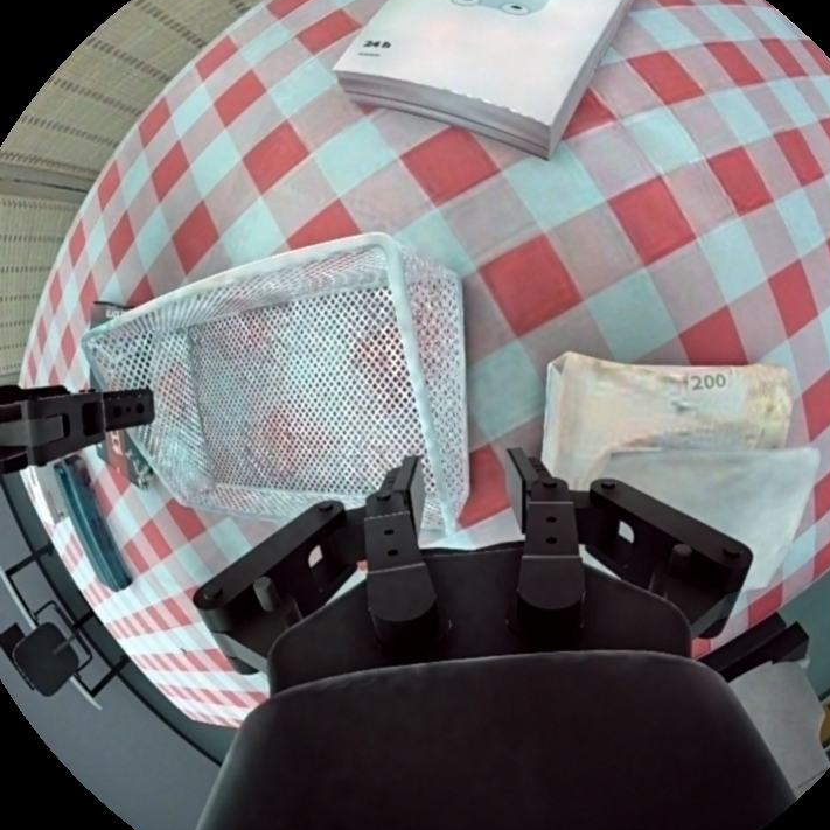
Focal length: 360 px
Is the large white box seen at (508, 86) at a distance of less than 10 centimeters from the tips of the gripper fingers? no
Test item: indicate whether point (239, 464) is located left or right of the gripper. left
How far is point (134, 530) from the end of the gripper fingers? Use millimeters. approx. 381 millimeters
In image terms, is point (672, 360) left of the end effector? no
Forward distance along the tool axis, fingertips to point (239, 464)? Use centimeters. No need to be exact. approx. 6 centimeters
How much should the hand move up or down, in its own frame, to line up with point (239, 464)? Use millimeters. down by 23 millimeters
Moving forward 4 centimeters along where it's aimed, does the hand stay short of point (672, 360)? no
